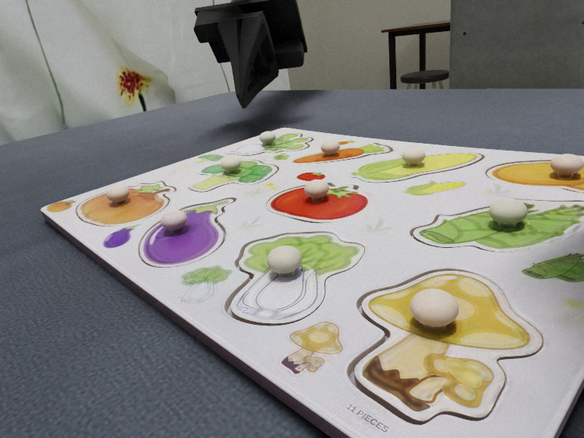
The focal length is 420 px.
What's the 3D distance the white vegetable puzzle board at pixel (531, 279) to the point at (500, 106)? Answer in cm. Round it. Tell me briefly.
Best guess: 33 cm.
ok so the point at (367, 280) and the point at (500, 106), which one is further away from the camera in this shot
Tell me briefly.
The point at (500, 106) is the farther one.
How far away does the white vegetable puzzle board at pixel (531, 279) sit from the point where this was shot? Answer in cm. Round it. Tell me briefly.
It's 14 cm away.
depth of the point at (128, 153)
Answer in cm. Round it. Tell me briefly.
The depth is 44 cm.
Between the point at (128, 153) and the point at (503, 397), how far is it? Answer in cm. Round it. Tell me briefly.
Around 42 cm.
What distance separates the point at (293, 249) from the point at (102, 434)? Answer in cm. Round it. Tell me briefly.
It comes to 9 cm.
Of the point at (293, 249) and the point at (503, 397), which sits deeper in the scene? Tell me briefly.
The point at (293, 249) is the more distant one.
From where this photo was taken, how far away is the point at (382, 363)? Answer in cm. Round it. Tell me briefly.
11 cm from the camera.
